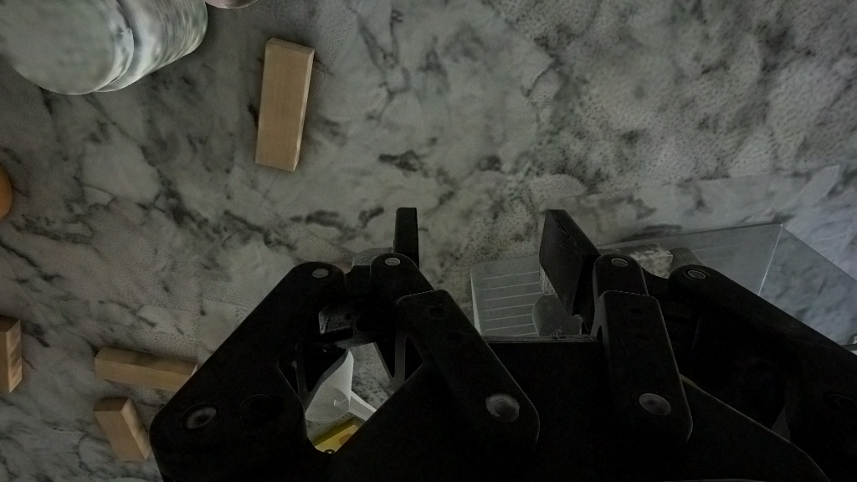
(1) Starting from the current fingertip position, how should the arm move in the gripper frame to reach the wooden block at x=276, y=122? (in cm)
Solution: left 10.3, then up 0.7, then forward 13.8
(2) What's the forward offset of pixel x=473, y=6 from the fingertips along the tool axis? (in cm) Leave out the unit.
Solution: 14.8
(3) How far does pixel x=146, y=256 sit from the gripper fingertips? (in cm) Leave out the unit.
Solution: 29.0
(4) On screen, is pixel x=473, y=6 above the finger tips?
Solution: yes
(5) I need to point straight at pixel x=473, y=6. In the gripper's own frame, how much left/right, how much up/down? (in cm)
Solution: right 1.7, then up 7.0
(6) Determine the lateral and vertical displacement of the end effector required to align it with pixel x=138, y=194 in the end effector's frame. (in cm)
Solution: left 20.9, then down 4.6
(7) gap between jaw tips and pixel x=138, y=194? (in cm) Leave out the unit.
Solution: 26.7
